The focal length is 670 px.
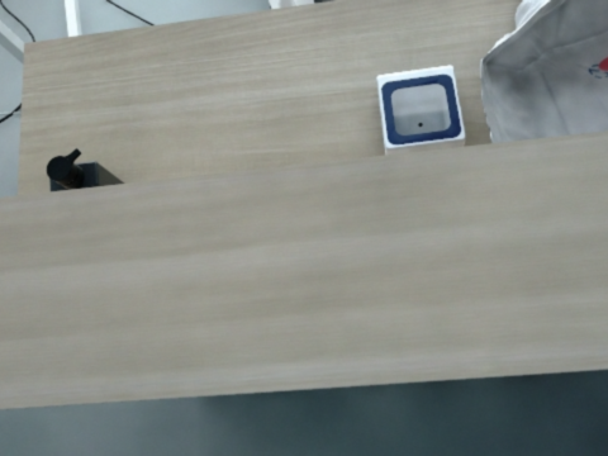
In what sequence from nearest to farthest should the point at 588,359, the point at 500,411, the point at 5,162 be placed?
1. the point at 588,359
2. the point at 500,411
3. the point at 5,162

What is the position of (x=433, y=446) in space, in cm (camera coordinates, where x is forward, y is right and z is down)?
(146.7, 28.5, 48.0)

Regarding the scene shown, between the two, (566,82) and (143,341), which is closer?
(143,341)

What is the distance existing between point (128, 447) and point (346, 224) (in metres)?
1.20

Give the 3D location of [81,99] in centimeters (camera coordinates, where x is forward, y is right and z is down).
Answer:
(94.6, -31.6, -18.3)

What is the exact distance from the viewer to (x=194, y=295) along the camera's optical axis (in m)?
0.58

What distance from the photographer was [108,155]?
0.92 meters

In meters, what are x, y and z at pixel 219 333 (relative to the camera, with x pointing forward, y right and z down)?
(0.568, -0.072, 0.090)

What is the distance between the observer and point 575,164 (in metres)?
0.56

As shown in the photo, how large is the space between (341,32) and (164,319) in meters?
0.51

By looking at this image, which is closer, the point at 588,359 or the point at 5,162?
the point at 588,359

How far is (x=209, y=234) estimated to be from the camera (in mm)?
591

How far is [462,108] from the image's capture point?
0.86 meters

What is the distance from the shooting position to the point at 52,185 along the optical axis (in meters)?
0.81

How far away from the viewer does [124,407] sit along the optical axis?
1584mm

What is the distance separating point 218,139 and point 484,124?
0.35m

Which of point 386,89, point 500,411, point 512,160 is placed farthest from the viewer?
point 500,411

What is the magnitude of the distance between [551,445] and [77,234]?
3.934ft

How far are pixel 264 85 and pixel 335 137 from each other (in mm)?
126

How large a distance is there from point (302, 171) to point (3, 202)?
0.937ft

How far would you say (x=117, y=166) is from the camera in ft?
3.00

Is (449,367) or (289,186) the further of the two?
(289,186)

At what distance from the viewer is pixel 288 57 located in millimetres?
916
